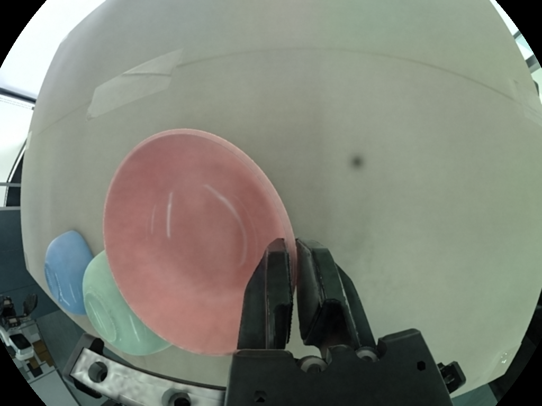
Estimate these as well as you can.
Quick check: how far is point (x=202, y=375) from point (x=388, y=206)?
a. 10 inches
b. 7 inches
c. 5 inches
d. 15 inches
a. 10 inches
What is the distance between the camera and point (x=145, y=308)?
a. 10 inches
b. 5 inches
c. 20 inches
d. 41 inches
b. 5 inches
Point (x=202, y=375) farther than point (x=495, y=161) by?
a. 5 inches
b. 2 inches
b. 2 inches
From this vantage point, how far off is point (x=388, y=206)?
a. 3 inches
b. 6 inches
b. 6 inches
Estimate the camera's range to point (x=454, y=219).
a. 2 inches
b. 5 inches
b. 5 inches
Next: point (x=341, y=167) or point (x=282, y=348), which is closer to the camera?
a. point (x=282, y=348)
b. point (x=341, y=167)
a. point (x=282, y=348)
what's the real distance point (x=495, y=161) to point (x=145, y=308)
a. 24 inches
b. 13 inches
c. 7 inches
b. 13 inches
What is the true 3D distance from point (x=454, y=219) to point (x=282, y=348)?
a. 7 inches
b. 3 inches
a. 7 inches
